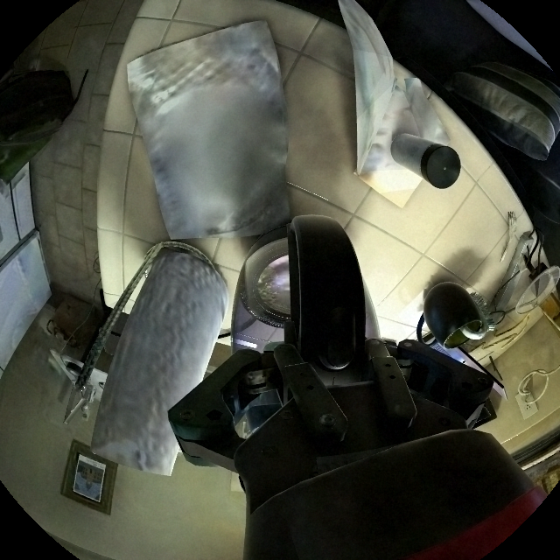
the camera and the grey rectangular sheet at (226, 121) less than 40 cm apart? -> Yes.
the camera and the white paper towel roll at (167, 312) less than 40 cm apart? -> Yes.
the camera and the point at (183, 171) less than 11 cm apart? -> No.
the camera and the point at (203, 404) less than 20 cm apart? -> Yes.
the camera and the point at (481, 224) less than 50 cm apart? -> Yes.
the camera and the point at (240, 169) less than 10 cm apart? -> No.
